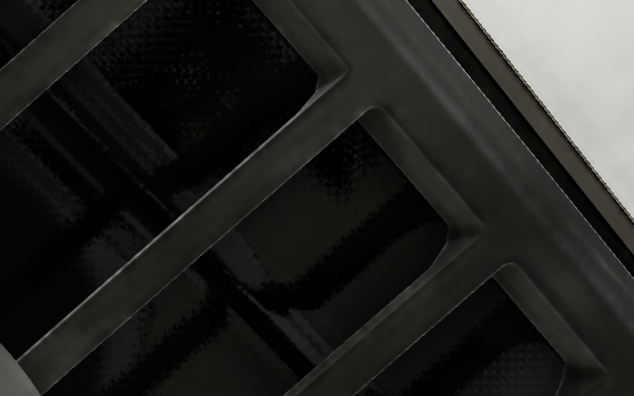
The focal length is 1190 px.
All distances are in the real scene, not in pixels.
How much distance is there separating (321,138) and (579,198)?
0.28m

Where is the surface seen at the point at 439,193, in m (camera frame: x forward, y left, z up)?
(0.286, -0.030, 0.001)

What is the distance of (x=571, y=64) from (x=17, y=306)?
166 millimetres

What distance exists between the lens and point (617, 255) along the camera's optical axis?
22.19 inches

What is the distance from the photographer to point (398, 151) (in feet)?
0.93

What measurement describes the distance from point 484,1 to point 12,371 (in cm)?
15.0

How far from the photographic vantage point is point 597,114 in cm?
31.5

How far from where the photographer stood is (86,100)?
11.92 inches

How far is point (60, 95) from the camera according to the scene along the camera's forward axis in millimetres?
303

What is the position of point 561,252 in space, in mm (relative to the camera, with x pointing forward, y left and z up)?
(283, -59, -13)

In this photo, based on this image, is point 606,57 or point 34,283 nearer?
point 606,57

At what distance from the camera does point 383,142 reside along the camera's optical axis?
0.29m

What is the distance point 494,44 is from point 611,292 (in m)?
0.07

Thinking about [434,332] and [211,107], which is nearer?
[211,107]

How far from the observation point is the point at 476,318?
327 millimetres

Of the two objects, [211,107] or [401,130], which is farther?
[211,107]

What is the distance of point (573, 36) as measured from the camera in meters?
0.31
